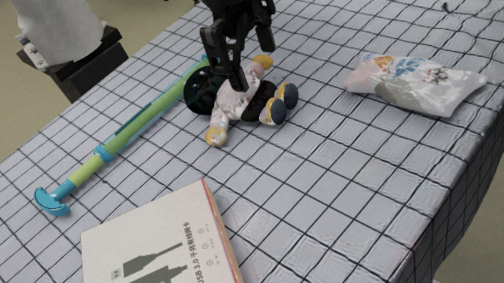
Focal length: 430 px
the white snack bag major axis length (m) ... 0.163
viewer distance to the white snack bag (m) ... 0.596
